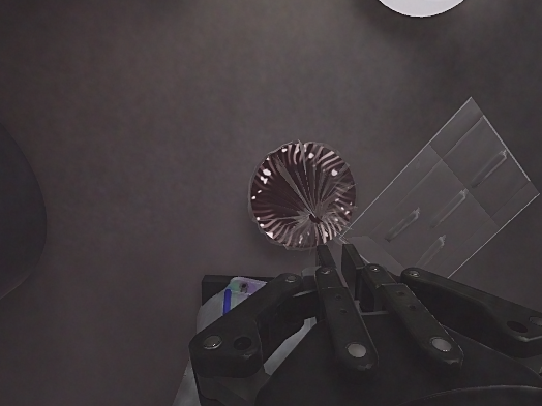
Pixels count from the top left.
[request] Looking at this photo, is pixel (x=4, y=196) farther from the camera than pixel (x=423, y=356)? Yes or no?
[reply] yes
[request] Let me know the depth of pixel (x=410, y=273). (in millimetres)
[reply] Somewhere near 110 mm.
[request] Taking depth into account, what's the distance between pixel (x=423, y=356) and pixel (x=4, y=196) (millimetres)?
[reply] My estimate is 480 mm.
